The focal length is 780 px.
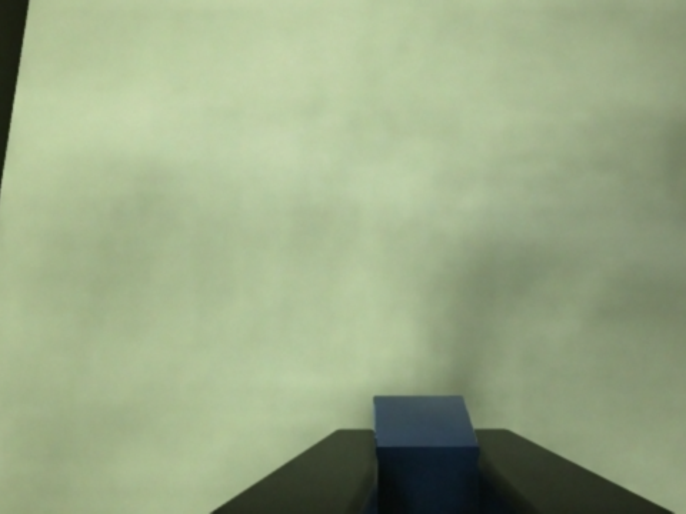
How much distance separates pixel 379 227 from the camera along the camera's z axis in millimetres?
112

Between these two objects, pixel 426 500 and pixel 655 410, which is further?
pixel 655 410

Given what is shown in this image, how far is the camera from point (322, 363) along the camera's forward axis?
108mm

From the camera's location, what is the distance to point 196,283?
0.366 feet

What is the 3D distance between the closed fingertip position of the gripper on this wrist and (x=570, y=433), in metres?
0.035

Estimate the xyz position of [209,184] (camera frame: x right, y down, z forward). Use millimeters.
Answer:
(-20, -11, 115)

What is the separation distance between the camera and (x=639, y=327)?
10.7cm

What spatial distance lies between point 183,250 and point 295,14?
1.61 inches

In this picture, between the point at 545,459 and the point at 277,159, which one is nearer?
the point at 545,459

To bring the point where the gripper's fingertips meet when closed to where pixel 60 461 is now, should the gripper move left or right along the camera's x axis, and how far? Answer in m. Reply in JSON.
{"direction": "left", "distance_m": 0.045}

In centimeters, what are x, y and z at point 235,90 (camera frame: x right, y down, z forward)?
(-1.6, -2.5, 11.9)

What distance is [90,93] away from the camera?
0.394 feet

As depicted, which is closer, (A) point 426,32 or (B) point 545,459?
(B) point 545,459

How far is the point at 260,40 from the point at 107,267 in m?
0.042

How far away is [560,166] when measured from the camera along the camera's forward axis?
0.373 feet

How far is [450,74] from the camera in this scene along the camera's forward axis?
11.8 cm

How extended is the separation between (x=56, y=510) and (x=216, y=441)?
22mm

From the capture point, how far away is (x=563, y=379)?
0.347 ft

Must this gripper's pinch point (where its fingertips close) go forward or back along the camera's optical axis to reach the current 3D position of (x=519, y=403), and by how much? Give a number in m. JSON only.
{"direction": "forward", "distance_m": 0.027}

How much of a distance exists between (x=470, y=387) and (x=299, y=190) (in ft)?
0.123

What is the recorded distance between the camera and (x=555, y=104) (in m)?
0.116

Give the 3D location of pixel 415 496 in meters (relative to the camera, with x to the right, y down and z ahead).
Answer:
(0.006, 0.020, 0.065)

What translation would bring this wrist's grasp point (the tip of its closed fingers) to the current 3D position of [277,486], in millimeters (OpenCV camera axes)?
(-12, -6, -21)

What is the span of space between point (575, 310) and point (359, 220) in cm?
3.3

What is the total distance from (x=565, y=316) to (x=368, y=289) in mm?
28
